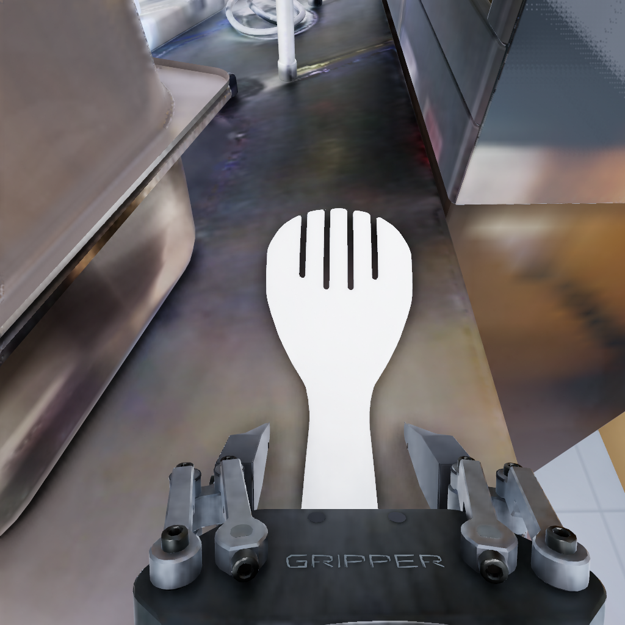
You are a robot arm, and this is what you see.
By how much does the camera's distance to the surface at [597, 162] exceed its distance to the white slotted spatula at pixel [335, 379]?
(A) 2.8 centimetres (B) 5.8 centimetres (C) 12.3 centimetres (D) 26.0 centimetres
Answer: B
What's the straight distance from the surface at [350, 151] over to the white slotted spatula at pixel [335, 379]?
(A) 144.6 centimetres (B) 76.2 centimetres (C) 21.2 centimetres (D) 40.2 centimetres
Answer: C
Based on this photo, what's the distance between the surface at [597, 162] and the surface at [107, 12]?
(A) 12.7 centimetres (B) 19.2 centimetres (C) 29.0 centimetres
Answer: C
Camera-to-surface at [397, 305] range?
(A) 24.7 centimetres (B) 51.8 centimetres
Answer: A
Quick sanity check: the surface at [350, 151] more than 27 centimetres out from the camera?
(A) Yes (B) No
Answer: A
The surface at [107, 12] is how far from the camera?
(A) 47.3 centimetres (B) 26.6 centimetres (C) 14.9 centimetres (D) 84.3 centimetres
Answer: C
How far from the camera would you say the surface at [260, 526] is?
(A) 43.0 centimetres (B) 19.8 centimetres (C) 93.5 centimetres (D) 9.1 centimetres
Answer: D
